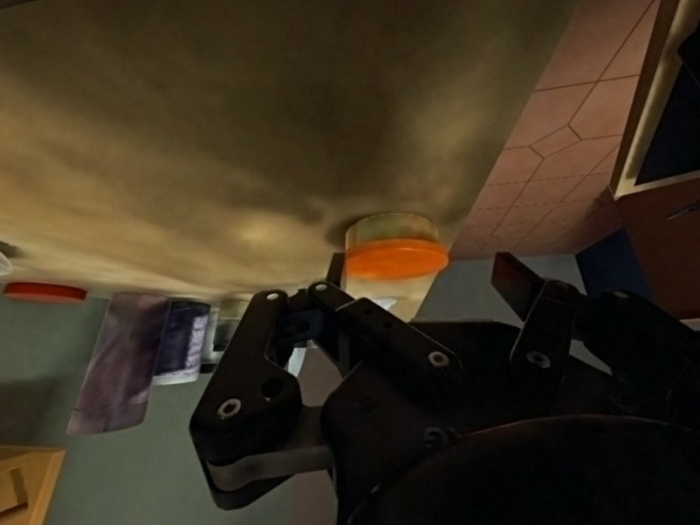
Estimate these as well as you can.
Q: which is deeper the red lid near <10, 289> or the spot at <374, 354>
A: the red lid near <10, 289>
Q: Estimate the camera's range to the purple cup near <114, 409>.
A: 15.0 inches
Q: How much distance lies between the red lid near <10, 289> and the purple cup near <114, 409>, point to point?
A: 7.6 inches
